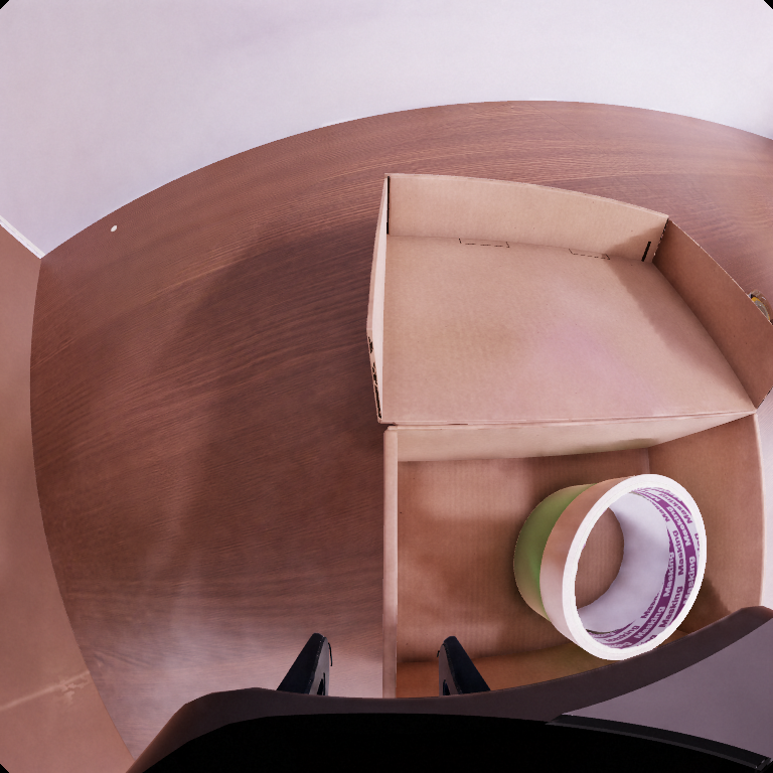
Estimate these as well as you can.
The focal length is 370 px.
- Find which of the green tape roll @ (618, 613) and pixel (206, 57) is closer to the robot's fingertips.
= green tape roll @ (618, 613)
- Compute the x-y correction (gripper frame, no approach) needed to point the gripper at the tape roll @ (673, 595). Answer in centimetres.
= right: 15.0, then down: 3.7
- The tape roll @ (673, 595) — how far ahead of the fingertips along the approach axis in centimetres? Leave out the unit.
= 2.5
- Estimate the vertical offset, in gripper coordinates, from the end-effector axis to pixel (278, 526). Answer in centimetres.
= down: 3.7
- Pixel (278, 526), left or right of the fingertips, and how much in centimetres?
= left: 6.4
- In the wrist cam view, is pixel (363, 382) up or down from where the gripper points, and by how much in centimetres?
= up: 3.8
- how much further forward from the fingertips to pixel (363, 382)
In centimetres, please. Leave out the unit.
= 15.6
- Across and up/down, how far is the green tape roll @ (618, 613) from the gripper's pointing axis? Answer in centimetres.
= right: 13.4, then down: 6.6
